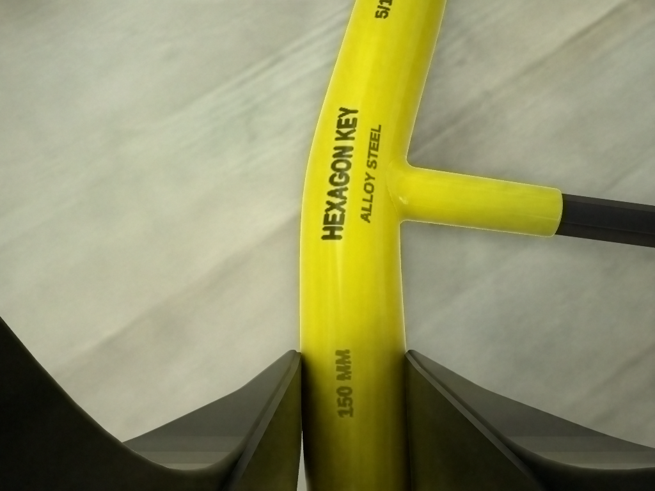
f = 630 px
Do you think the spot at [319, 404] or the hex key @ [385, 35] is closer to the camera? spot at [319, 404]
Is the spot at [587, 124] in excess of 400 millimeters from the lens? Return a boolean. false
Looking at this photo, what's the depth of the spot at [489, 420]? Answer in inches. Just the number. 2.7
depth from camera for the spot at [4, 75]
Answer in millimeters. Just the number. 169
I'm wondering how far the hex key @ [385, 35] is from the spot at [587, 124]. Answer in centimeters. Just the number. 7.8
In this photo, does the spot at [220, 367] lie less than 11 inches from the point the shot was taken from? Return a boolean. true
